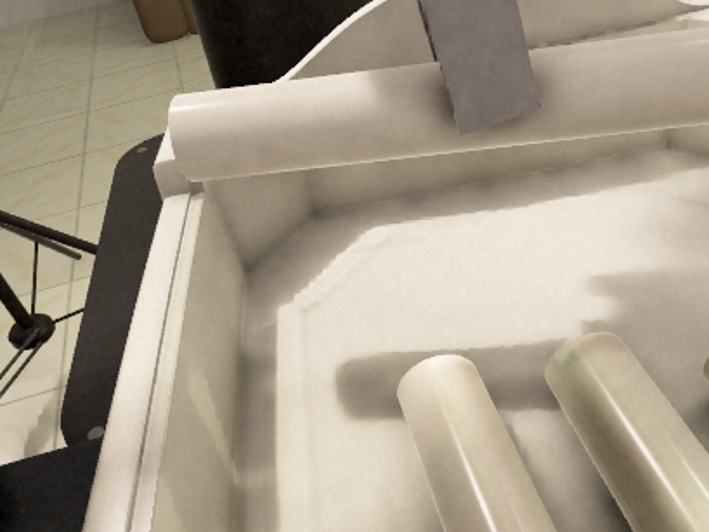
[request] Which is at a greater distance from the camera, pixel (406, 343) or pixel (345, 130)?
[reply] pixel (406, 343)
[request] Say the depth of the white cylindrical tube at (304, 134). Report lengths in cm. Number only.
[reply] 17.8
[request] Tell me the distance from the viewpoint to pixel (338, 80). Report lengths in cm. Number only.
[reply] 17.9
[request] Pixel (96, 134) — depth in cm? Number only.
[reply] 181.7
